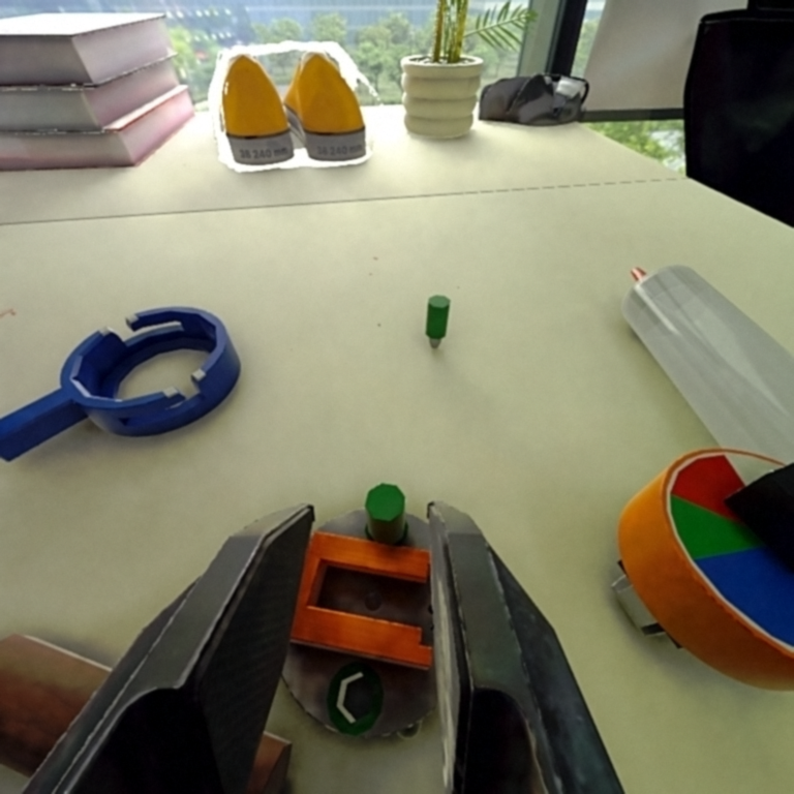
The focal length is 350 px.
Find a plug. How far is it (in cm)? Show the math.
Location: (379, 502)
Endpoints: (365, 512), (405, 514)
Apparent span = √((405 − 365)² + (514 − 512)²) = 40 px
True span ≈ 1.1 cm
Depth = focal length × true span ÷ apparent span = 350 × 1.1 ÷ 40 = 9.6 cm
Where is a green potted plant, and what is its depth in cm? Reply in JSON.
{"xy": [433, 91], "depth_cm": 43.2}
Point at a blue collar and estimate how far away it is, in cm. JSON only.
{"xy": [89, 369], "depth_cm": 16.6}
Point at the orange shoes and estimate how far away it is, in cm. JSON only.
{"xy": [252, 101], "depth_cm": 34.8}
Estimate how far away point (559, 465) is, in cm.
14.8
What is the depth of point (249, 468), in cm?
14.7
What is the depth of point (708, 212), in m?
0.317
